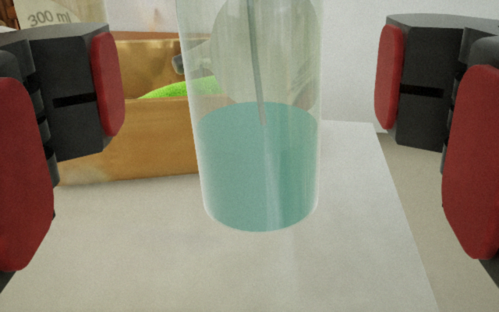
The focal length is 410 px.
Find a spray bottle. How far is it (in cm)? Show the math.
Location: (242, 119)
Edge pixels: (191, 117), (321, 117)
Apparent size = 321 − 191 = 130 px
Actual size ≈ 5.7 cm
Distance = focal length × actual size / apparent size = 410 × 5.7 / 130 = 18.0 cm
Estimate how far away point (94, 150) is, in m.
0.136
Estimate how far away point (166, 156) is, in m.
0.327
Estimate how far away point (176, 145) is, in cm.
32.3
